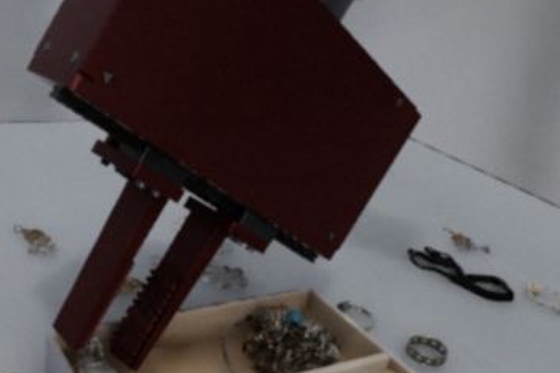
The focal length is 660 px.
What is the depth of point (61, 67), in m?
0.23
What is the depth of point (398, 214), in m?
0.55
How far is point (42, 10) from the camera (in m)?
0.61
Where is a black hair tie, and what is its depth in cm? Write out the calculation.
Pixel: (487, 294)
Endpoints: (408, 250), (513, 297)
Size in the image = sqrt((513 - 408)**2 + (297 - 250)**2) = 115 px
Actual size ~ 7.9 cm
Depth = focal length * actual size / size in the image = 660 * 7.9 / 115 = 45.3 cm
